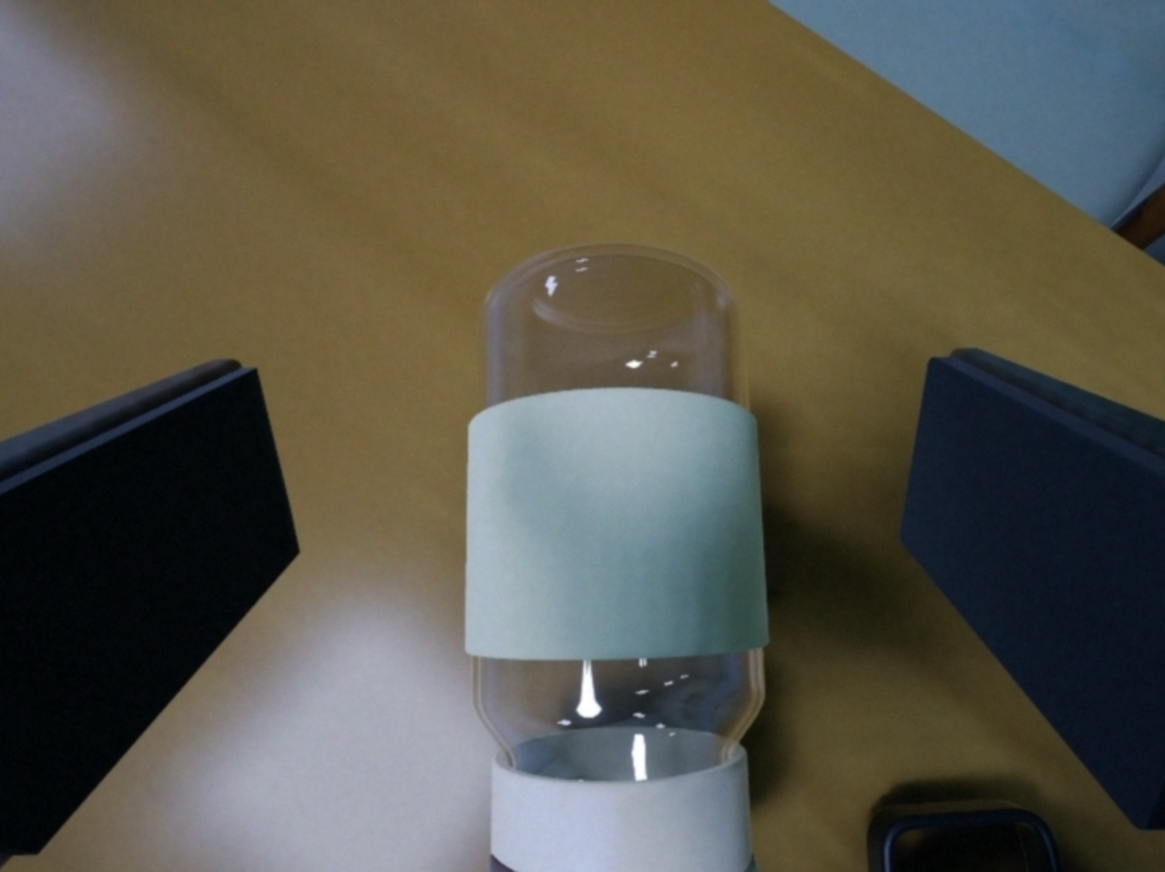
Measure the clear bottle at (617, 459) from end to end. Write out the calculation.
Physical size ~ 12.3 cm
Opposite edges: (617, 241), (617, 780)
Size in the image = 780 - 241 = 539 px
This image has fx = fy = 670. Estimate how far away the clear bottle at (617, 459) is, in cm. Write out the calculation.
Distance = focal length * physical size / size in the image = 670 * 12.3 / 539 = 15.3 cm
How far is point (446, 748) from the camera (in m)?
0.217
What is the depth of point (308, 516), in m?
0.229
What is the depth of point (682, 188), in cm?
25.0
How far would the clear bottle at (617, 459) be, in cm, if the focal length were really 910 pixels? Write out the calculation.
Distance = focal length * physical size / size in the image = 910 * 12.3 / 539 = 20.8 cm
